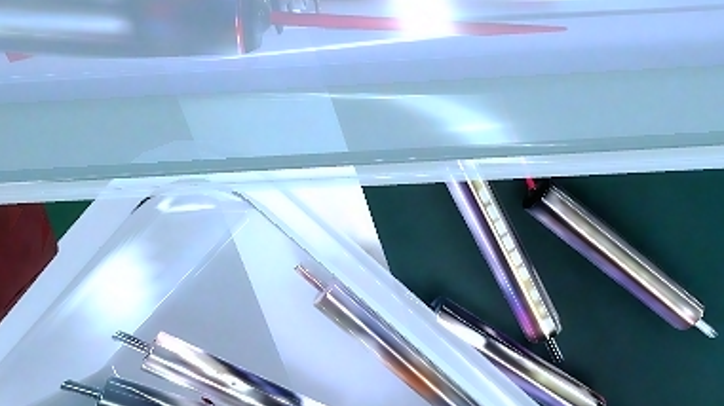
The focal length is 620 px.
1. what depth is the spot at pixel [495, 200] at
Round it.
7 inches
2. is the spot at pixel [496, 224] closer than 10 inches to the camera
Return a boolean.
true
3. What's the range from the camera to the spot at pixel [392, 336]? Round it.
7 inches
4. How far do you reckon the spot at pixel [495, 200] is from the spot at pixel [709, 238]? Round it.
3 inches
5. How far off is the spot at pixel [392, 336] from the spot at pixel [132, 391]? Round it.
3 inches
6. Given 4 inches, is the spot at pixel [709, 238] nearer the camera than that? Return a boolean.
false
